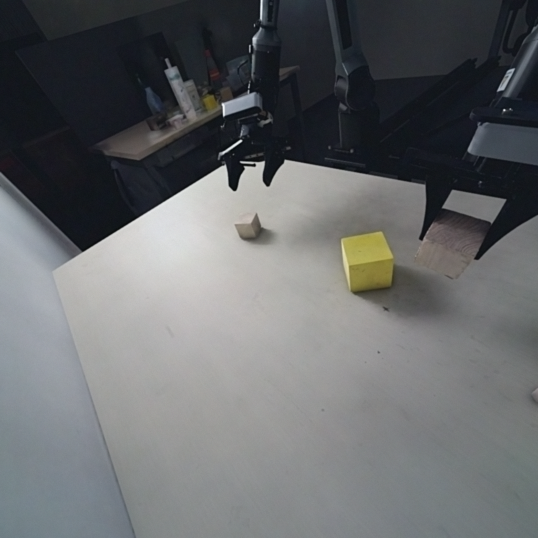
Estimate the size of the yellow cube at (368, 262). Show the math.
Real size ≈ 8.4 cm
Endpoints: (364, 234), (372, 289)
Size in the image = √((372 - 364)² + (289 - 234)²) = 56 px
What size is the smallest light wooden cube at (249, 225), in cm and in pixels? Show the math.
Real size ≈ 6.2 cm
Endpoints: (234, 225), (261, 225)
Size in the image = 261 - 234 = 27 px
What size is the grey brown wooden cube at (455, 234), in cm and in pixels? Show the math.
Real size ≈ 6.9 cm
Endpoints: (437, 272), (465, 214)
Size in the image = √((465 - 437)² + (272 - 214)²) = 64 px
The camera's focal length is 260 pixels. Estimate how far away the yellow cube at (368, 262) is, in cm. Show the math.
Depth = focal length · real size / size in the image = 260 · 8.4 / 56 = 39.0 cm
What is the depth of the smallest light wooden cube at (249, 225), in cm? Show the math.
Depth = focal length · real size / size in the image = 260 · 6.2 / 27 = 59.7 cm
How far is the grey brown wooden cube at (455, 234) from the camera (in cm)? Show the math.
Depth = focal length · real size / size in the image = 260 · 6.9 / 64 = 28.0 cm
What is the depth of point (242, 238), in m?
0.573
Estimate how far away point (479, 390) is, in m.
0.274
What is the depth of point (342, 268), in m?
0.440
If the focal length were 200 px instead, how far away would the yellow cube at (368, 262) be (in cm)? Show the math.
Depth = focal length · real size / size in the image = 200 · 8.4 / 56 = 30.0 cm
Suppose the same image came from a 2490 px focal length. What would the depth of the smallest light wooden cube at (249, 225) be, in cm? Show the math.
Depth = focal length · real size / size in the image = 2490 · 6.2 / 27 = 571.8 cm
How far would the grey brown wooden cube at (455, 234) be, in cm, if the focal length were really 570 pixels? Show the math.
Depth = focal length · real size / size in the image = 570 · 6.9 / 64 = 61.5 cm
